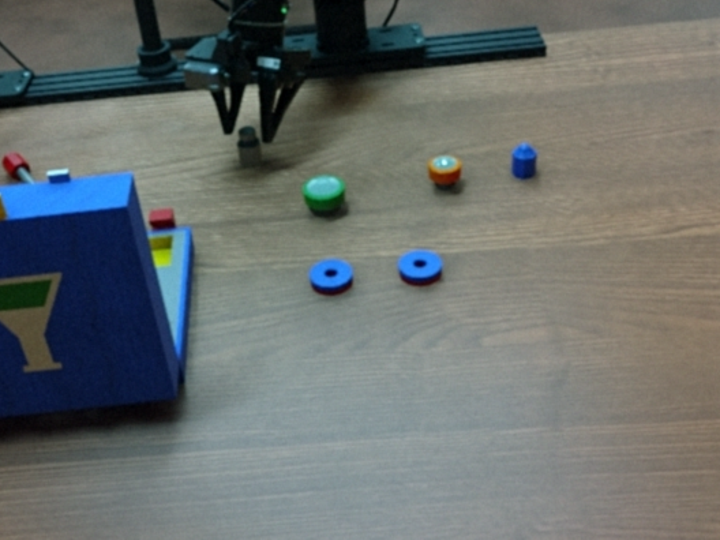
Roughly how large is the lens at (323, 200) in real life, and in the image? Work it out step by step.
Real span ~ 4.1 cm
Endpoints: (323, 176), (323, 217)
Apparent span = 217 - 176 = 41 px
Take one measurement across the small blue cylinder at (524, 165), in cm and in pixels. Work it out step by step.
Real span ~ 3.7 cm
Endpoints: (524, 143), (524, 179)
Apparent span = 179 - 143 = 36 px
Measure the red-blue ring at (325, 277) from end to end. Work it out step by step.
Real span ~ 3.8 cm
Endpoints: (309, 277), (353, 277)
Apparent span = 353 - 309 = 44 px
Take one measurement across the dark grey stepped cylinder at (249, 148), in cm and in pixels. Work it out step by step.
Real span ~ 4.5 cm
Endpoints: (246, 125), (252, 167)
Apparent span = sqrt((252 - 246)**2 + (167 - 125)**2) = 42 px
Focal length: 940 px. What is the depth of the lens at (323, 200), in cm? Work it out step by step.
Depth = focal length * real span / apparent span = 940 * 4.1 / 41 = 94.0 cm
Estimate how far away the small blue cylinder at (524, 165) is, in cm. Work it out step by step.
Depth = focal length * real span / apparent span = 940 * 3.7 / 36 = 96.6 cm
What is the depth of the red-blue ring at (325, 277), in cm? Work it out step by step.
Depth = focal length * real span / apparent span = 940 * 3.8 / 44 = 81.2 cm
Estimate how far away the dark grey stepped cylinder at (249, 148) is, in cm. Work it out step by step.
Depth = focal length * real span / apparent span = 940 * 4.5 / 42 = 100.7 cm
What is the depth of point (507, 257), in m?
0.84
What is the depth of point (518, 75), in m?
1.11
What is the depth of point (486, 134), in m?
1.01
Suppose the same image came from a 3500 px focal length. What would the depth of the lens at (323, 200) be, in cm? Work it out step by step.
Depth = focal length * real span / apparent span = 3500 * 4.1 / 41 = 350.0 cm
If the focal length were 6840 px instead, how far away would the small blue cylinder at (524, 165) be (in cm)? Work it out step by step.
Depth = focal length * real span / apparent span = 6840 * 3.7 / 36 = 703.0 cm
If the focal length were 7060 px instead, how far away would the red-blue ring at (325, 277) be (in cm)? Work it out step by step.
Depth = focal length * real span / apparent span = 7060 * 3.8 / 44 = 609.7 cm
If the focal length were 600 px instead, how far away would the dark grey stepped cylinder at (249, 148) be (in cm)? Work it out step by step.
Depth = focal length * real span / apparent span = 600 * 4.5 / 42 = 64.3 cm
